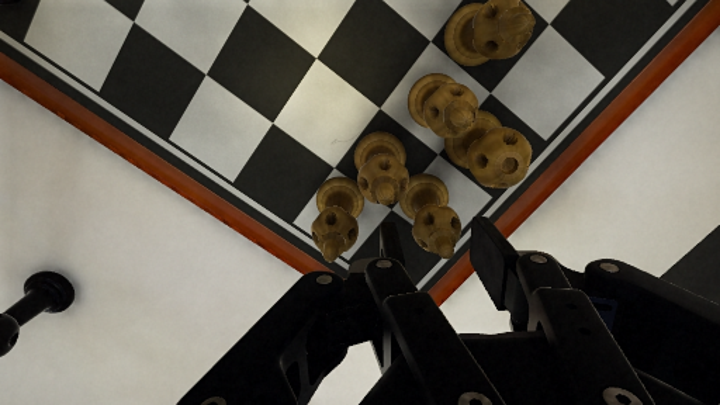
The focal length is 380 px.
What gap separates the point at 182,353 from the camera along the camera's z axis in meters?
0.269

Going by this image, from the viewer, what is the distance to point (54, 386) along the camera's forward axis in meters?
0.280

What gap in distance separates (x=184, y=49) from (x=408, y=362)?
18.0 centimetres

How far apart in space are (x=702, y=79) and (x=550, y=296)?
0.631 feet

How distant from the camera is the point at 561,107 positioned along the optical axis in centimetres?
19.5

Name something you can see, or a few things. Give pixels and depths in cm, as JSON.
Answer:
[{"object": "tan pawn", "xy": [422, 200], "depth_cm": 19.2}]

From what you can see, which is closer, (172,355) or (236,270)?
(236,270)

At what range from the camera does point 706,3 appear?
17.8 centimetres

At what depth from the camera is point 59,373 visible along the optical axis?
0.906 feet

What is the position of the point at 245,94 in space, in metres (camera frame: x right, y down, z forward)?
(-0.058, -0.055, 0.195)

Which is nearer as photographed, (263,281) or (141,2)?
(141,2)

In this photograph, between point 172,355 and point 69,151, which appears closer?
point 69,151

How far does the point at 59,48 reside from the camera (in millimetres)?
189

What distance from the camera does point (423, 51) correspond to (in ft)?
0.613

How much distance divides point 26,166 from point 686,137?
0.376 meters

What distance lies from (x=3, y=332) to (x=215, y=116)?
16.2 centimetres

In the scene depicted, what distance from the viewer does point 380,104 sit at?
19.6cm

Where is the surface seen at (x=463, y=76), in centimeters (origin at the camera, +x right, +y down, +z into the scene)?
(5.1, -6.3, 19.1)
